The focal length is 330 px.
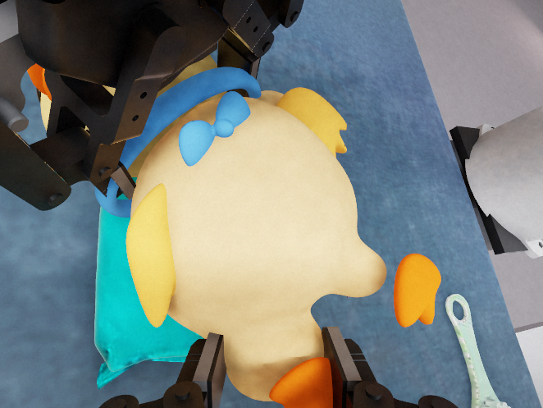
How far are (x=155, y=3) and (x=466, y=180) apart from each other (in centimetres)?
44.5

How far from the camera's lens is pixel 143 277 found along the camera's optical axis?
124 millimetres

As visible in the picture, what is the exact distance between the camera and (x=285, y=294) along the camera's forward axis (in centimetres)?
13.1

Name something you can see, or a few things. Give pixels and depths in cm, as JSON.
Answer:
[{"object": "yellow duck toy", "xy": [254, 166], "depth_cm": 12.5}]

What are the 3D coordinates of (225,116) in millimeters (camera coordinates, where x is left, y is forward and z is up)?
(18, 130, 35)

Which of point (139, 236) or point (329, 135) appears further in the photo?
point (329, 135)

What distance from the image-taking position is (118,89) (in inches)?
3.70

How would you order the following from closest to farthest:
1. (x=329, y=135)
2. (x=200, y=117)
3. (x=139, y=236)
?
(x=139, y=236), (x=200, y=117), (x=329, y=135)

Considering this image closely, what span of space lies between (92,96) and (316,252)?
0.10 m

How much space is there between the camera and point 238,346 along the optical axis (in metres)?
0.14

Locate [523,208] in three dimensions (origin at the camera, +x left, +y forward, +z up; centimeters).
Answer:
(-28.8, 38.3, -0.5)

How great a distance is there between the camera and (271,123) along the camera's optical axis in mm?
137

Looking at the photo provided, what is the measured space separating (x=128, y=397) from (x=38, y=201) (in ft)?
0.23

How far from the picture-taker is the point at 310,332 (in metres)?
0.15

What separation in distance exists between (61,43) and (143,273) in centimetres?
8.1

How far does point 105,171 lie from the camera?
0.12 metres

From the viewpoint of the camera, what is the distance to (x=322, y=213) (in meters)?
0.13

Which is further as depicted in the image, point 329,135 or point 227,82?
point 329,135
